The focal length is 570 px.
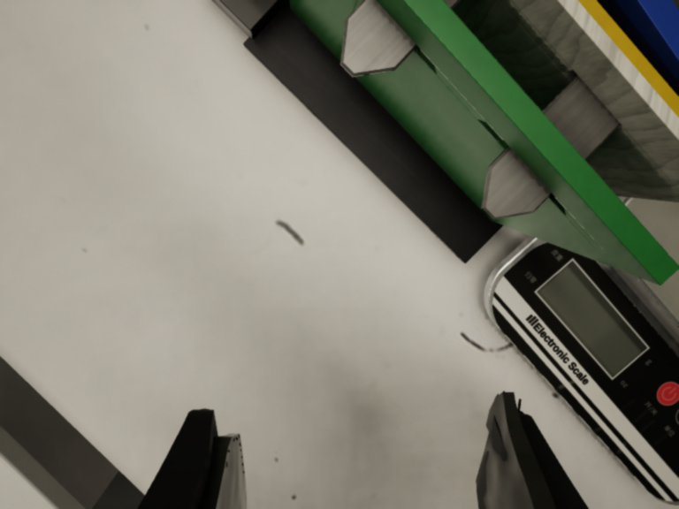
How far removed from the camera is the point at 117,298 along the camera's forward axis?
0.247 metres

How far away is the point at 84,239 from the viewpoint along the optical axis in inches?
9.52

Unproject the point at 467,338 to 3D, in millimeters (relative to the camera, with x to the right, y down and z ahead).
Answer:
(58, 39, 262)

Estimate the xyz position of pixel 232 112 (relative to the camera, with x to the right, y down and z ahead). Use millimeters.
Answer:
(-45, -59, 238)

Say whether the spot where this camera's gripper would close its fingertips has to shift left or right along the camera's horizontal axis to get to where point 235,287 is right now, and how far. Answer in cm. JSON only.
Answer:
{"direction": "left", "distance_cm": 4.9}

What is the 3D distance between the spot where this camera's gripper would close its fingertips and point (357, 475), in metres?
0.182

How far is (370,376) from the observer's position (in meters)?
0.261

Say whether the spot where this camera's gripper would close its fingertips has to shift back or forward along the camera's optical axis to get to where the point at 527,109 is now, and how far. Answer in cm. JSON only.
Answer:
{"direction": "forward", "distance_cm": 1.9}

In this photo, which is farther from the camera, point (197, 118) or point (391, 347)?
point (391, 347)

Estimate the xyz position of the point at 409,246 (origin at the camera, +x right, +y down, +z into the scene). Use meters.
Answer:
(0.031, -0.004, 0.253)

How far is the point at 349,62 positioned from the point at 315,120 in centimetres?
11.2

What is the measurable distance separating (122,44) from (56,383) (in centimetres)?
14.7

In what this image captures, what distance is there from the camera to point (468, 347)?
262 millimetres

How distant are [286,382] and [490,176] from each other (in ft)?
0.509

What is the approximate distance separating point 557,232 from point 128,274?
173 millimetres

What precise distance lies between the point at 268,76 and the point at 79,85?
0.250 feet

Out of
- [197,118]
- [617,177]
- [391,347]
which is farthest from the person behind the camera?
[391,347]

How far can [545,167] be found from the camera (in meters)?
0.126

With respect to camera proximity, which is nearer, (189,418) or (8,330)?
(189,418)

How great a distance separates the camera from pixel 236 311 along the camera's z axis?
25.2 cm

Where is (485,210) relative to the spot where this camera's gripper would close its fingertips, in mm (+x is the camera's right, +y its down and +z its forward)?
(32, -44, 39)

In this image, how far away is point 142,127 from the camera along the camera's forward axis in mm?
236

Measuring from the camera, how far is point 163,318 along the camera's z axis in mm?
250

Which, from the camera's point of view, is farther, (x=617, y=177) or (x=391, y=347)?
(x=391, y=347)

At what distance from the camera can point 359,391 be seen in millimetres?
262

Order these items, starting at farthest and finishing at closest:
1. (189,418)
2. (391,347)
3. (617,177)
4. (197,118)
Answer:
(391,347)
(197,118)
(617,177)
(189,418)
